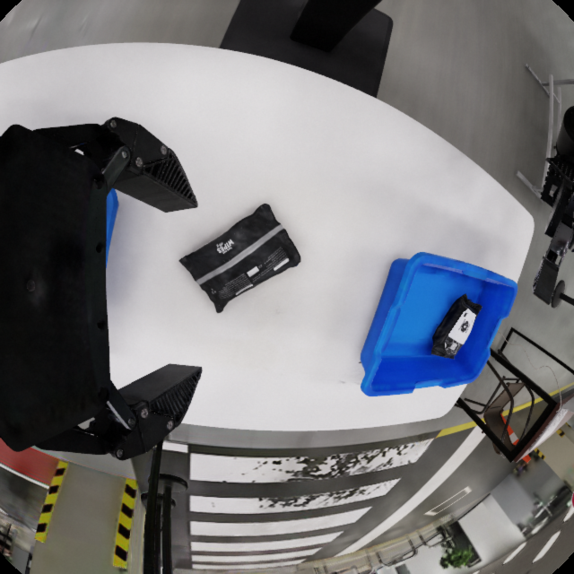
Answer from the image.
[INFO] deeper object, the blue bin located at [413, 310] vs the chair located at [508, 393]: the chair
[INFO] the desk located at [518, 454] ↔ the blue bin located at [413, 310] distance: 1.00 m
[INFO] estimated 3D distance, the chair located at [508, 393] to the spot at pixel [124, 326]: 2.05 m
